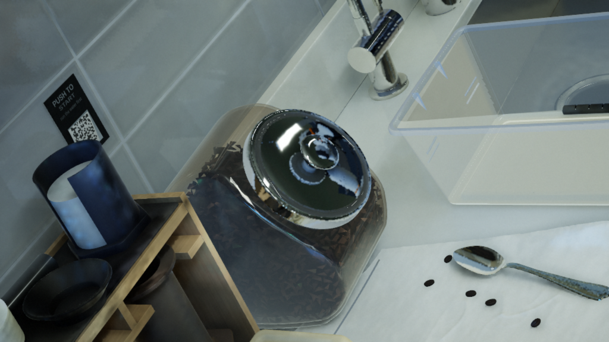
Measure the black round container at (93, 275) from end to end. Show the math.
True size ~ 7.6 cm
Edges: (26, 316), (111, 273)
Size in the image = sqrt((111 - 26)**2 + (316 - 273)**2) = 95 px
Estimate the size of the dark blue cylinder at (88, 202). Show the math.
True size ~ 11.1 cm
Edges: (55, 152), (122, 251)
Size in the image = sqrt((122 - 55)**2 + (251 - 152)**2) = 120 px
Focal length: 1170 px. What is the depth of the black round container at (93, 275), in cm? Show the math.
Distance from the camera = focal length * true size / size in the image = 1170 * 7.6 / 95 = 93.6 cm
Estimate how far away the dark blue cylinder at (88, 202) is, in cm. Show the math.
Distance from the camera = focal length * true size / size in the image = 1170 * 11.1 / 120 = 108.2 cm
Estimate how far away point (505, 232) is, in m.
1.164
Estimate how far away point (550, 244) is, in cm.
111.6
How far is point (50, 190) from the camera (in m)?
1.038
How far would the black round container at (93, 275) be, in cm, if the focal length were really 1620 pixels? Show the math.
Distance from the camera = focal length * true size / size in the image = 1620 * 7.6 / 95 = 129.6 cm
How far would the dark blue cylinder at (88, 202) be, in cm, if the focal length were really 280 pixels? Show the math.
Distance from the camera = focal length * true size / size in the image = 280 * 11.1 / 120 = 25.9 cm
